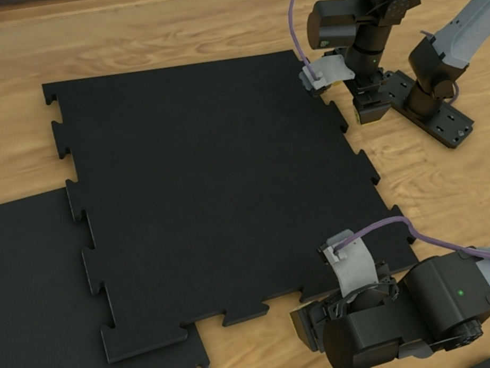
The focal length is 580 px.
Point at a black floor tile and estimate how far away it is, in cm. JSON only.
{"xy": [222, 143], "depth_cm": 96.4}
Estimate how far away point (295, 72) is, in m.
1.104
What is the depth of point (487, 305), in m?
0.563
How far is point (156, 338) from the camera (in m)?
0.743
